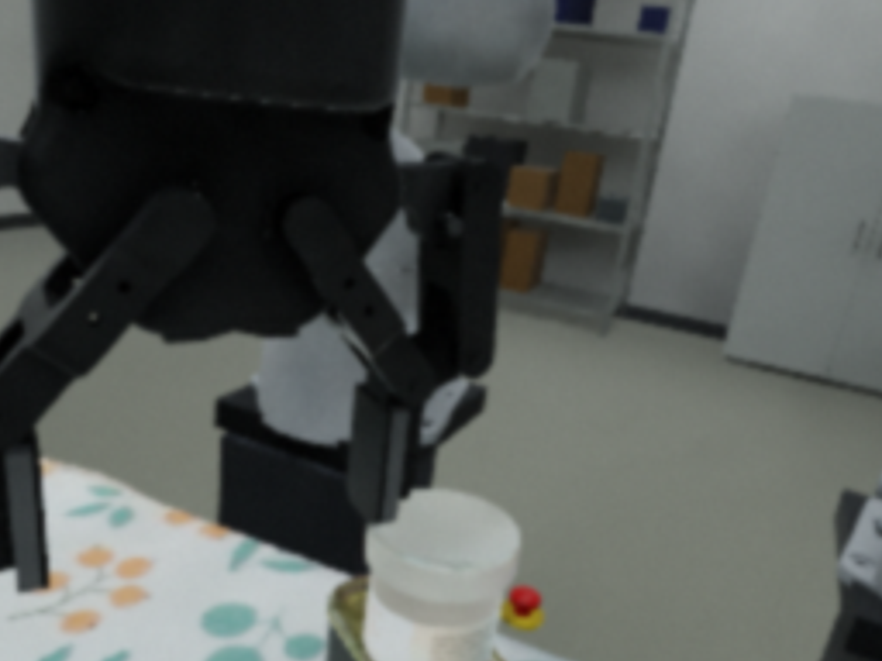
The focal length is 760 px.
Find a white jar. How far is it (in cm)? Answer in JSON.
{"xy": [442, 645], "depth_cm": 25.9}
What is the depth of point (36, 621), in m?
0.405
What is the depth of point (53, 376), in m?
0.158
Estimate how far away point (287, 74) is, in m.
0.135
